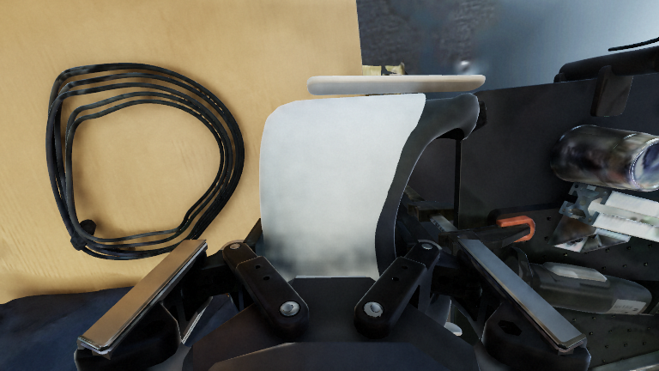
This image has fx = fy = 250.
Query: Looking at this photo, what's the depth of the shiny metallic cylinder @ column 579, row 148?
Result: I'd estimate 0.258 m.
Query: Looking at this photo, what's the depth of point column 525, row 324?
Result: I'd estimate 0.076 m.
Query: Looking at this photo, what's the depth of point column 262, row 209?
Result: I'd estimate 0.137 m.
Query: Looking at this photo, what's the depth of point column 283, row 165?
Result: I'd estimate 0.130 m.
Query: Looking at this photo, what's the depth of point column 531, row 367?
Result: I'd estimate 0.069 m.
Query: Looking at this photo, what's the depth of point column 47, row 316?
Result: I'd estimate 0.277 m.
